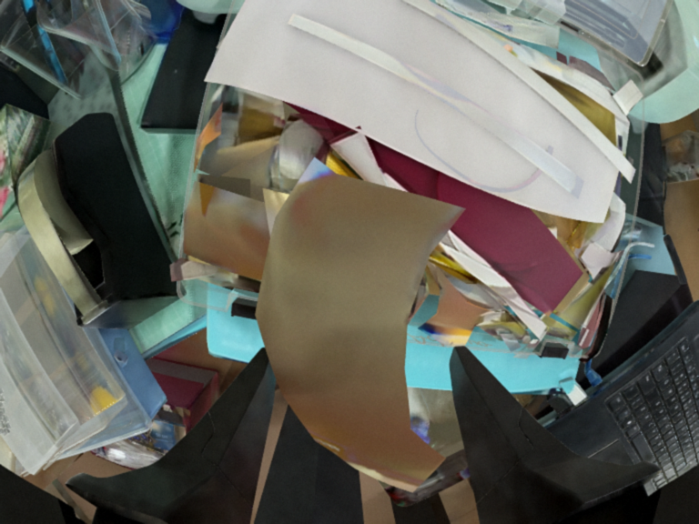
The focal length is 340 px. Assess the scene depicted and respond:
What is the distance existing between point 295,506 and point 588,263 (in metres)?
0.534

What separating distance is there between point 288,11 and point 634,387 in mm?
428

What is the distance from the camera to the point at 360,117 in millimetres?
185

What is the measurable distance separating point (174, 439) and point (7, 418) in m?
0.636

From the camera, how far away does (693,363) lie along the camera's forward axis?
203mm

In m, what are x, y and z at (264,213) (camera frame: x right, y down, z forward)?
(-0.051, -0.029, 0.198)

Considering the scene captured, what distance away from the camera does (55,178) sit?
0.185 metres

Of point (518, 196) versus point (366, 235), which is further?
point (518, 196)

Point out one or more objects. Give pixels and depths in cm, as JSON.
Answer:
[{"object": "thin white paper strip", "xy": [505, 136], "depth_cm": 19.0}, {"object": "black tape dispenser", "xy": [92, 194], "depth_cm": 21.0}, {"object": "large white paper sheet", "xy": [373, 89], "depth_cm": 18.3}]

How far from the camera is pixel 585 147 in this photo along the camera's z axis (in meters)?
0.194

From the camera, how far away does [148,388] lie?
10.65 inches

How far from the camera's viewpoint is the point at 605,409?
0.247m

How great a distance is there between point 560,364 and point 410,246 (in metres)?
0.251

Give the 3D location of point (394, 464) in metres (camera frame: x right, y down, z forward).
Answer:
(0.018, 0.082, 0.119)

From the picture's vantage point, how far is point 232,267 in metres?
0.206

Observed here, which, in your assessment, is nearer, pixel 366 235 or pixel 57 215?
pixel 366 235

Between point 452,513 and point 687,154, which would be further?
point 452,513

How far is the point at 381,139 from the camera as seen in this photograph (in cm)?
18.8
